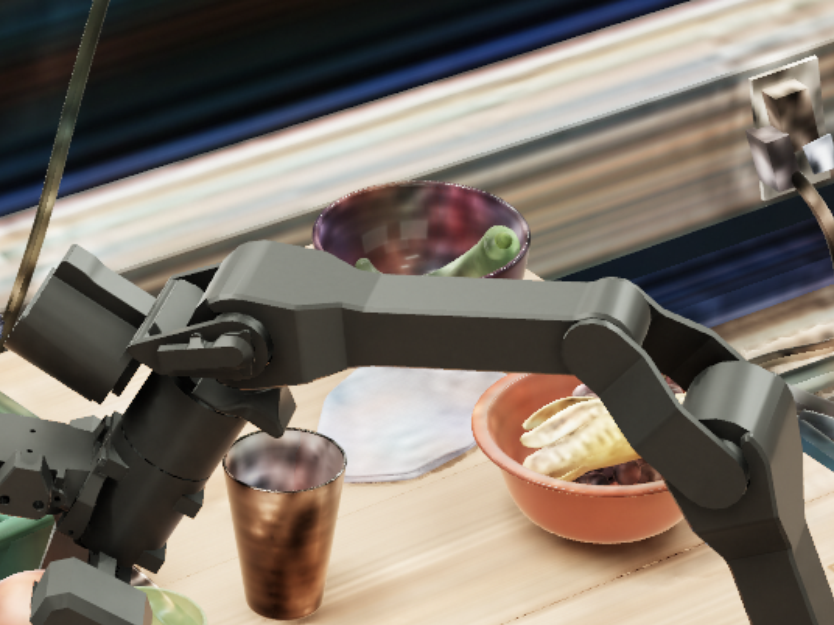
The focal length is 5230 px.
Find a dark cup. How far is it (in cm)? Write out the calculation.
Pixel: (291, 470)
Endpoints: (232, 523), (335, 523)
Span in pixels = 335 − 232 = 103 px
Physical span ≈ 6.2 cm
Depth = focal length × physical span ÷ span in pixels = 5230 × 6.2 ÷ 103 = 314.8 cm
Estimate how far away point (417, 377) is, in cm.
338.8
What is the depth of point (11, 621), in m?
2.809
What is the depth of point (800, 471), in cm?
268.4
